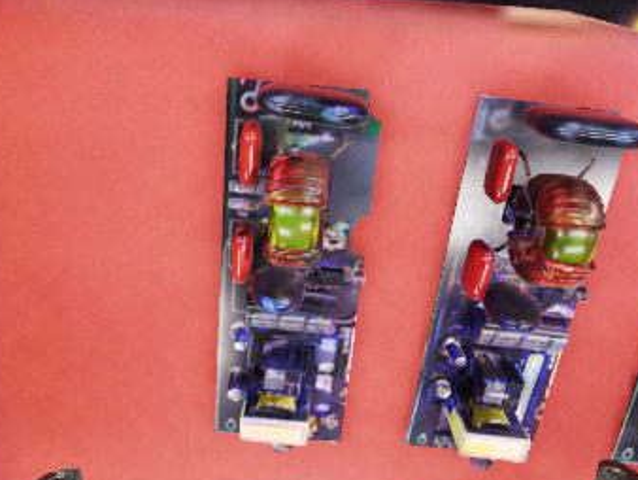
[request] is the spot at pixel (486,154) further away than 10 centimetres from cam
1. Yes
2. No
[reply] 1.
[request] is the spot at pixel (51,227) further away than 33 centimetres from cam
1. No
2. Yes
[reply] 1.
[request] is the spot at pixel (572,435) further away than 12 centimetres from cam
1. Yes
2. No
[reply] 1.
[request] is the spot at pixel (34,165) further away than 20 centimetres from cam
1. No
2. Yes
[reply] 2.
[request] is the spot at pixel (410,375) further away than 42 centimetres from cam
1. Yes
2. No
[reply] 2.
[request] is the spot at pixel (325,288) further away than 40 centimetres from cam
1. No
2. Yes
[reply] 1.
